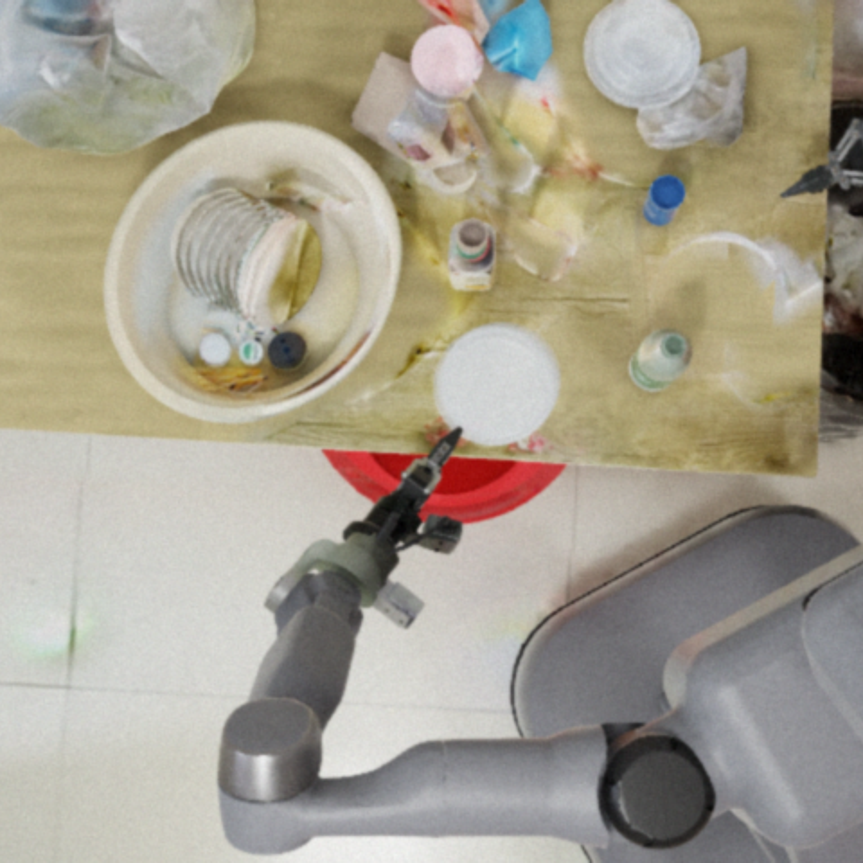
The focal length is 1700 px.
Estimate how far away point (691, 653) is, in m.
1.560
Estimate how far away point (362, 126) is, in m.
2.063
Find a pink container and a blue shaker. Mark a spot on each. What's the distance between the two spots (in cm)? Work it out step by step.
Pink container: at (448, 53), depth ~ 203.1 cm
Blue shaker: at (662, 200), depth ~ 204.3 cm
Difference across the image ~ 31.1 cm
Depth difference = 204.3 - 203.1 = 1.2 cm
Total distance = sqrt(difference across the image**2 + depth difference**2) = sqrt(31.1**2 + 1.2**2) = 31.1 cm
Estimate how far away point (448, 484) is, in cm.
270.5
